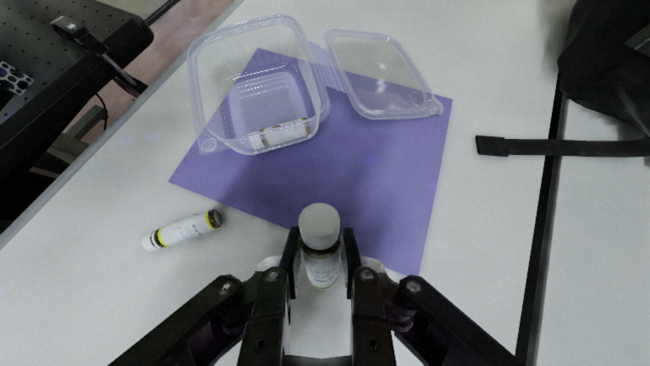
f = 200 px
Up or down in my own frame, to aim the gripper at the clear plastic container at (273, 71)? Shift up.
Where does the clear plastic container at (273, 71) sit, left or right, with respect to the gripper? Looks like left.
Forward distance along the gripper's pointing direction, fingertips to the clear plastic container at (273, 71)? About 251 mm, forward only.
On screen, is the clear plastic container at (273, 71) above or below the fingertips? The clear plastic container at (273, 71) appears above the fingertips in the 2D image.
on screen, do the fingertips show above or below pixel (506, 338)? In the picture, the fingertips are above pixel (506, 338).
